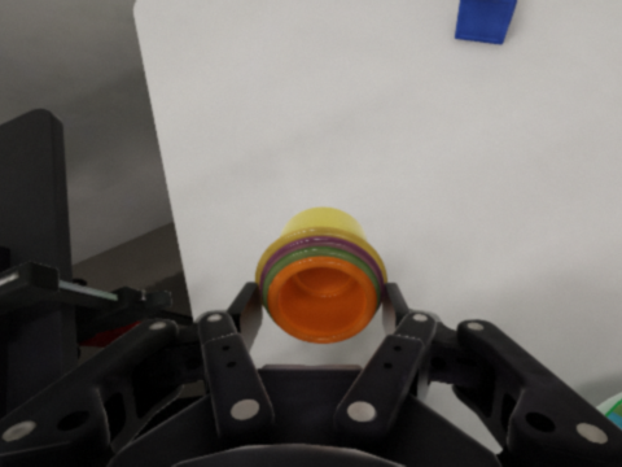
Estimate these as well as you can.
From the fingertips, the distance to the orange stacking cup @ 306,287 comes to 1.6 centimetres.
